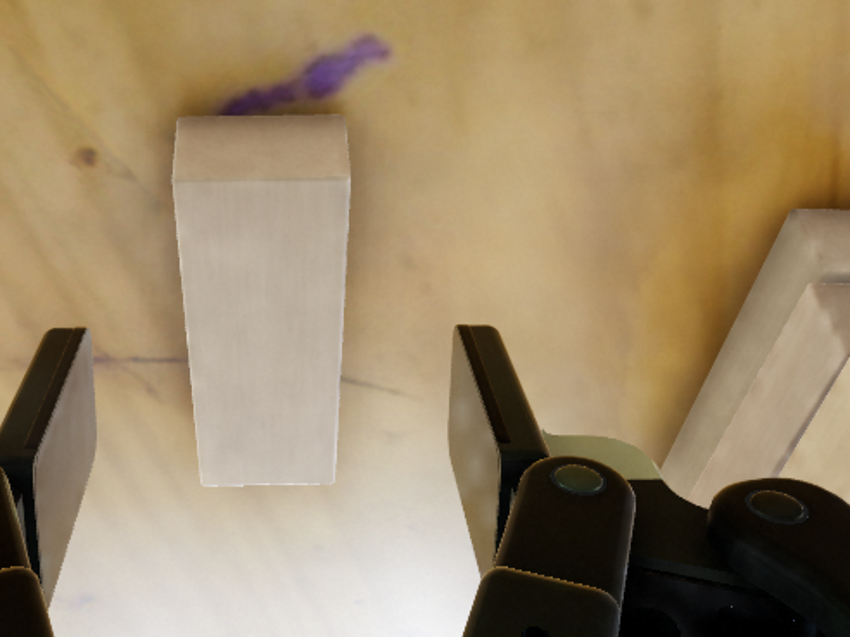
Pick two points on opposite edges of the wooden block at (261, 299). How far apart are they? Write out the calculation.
True size ≈ 2.5 cm
Edge pixels: (183, 299), (343, 299)
Size in the image = 343 - 183 = 160 px
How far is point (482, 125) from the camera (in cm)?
16.4
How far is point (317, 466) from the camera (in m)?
0.20
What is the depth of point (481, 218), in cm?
17.8
